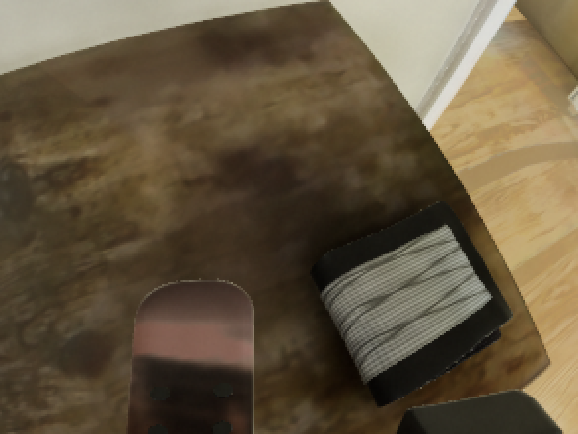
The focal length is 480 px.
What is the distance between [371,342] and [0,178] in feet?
0.80

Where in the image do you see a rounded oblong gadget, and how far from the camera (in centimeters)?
[176,375], 14.7 centimeters

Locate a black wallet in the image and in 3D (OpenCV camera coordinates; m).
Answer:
(446, 316), at (0.090, 0.054, 0.256)

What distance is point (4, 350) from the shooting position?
21.8 cm

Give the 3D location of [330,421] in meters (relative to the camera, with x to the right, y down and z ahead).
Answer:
(0.027, 0.111, 0.247)

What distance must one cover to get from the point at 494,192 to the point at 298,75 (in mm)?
1207

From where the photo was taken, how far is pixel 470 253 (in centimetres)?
29.5

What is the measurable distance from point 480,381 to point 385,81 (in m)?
0.23

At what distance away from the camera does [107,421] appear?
218mm

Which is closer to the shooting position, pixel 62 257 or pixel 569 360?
pixel 62 257

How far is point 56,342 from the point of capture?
228mm

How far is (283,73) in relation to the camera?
34.9 centimetres

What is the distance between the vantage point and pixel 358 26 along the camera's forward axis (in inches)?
20.28

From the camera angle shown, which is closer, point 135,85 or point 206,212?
point 206,212

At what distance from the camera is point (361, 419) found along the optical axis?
0.826 ft

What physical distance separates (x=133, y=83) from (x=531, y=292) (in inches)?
50.68

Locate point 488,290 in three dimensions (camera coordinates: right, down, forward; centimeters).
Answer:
(12.6, 4.4, 28.0)

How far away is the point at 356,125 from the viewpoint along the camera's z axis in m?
0.34
